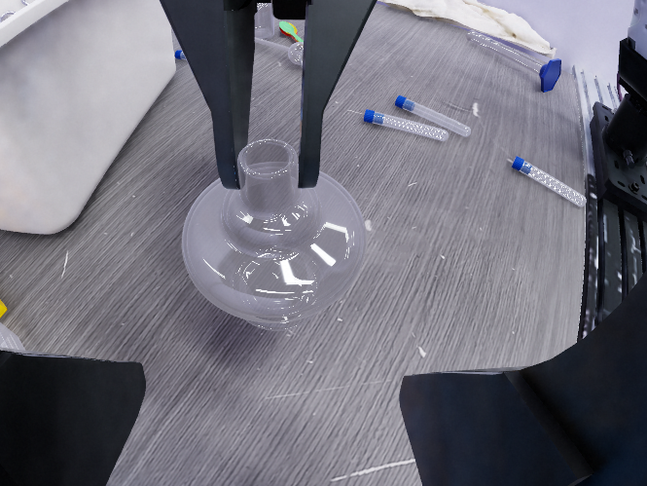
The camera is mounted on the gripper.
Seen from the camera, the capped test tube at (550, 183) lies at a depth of 33.0 centimeters.
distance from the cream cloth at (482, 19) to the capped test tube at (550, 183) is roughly 41.3 centimeters
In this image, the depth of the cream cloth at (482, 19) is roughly 56.2 centimeters.
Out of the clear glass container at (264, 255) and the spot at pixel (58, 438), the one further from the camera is the clear glass container at (264, 255).
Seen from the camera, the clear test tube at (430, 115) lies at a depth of 37.7 centimeters.
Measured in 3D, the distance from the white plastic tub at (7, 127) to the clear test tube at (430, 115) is 37.7 centimeters.
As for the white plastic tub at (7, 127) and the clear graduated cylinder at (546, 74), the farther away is the clear graduated cylinder.
